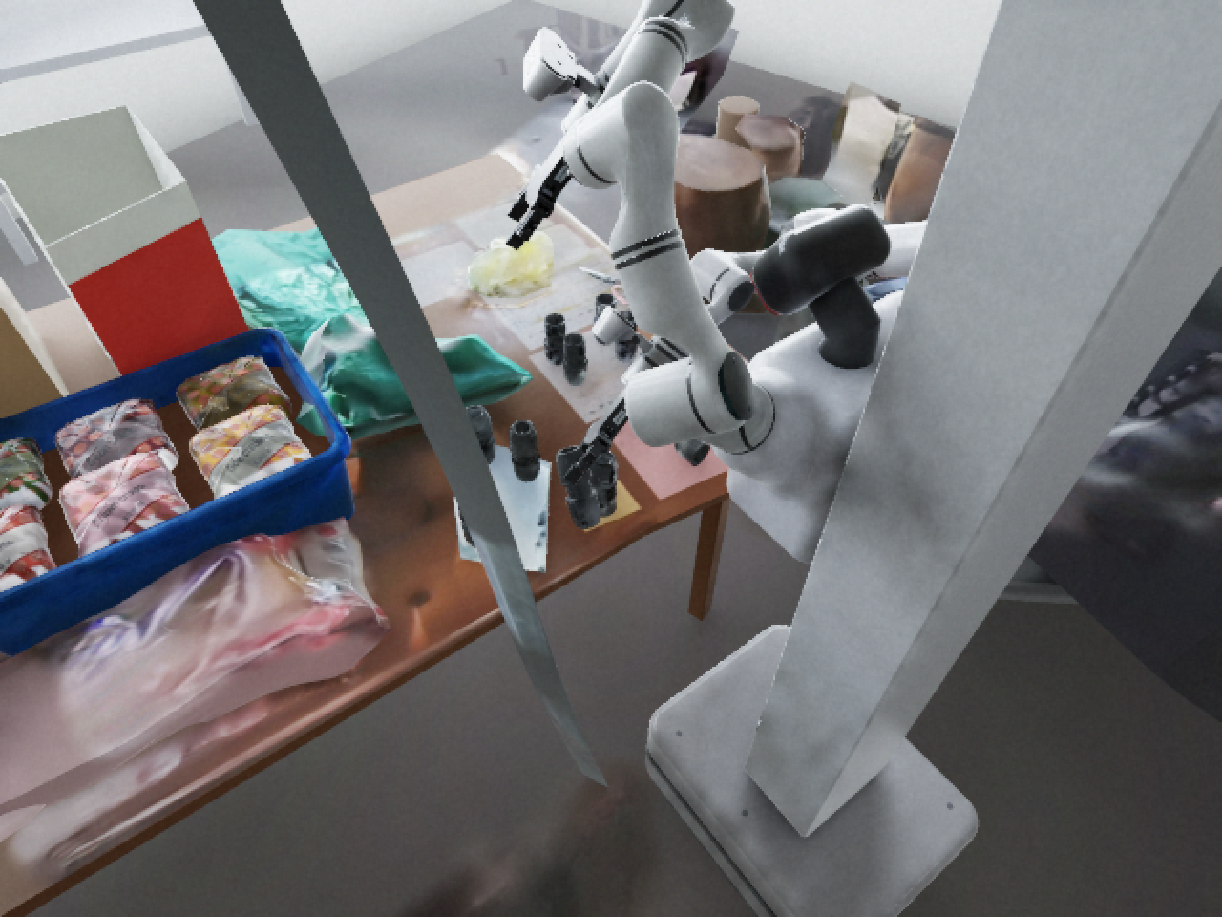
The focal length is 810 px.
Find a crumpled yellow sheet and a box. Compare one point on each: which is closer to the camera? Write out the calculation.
Crumpled yellow sheet: at (489, 277), depth ≈ 167.0 cm
Box: at (136, 220), depth ≈ 115.8 cm
Comparison: 115.8 < 167.0
Answer: box
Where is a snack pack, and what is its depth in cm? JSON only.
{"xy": [125, 509], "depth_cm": 107.5}
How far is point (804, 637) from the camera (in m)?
1.094
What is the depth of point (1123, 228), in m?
0.525
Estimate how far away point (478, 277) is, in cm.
166.9
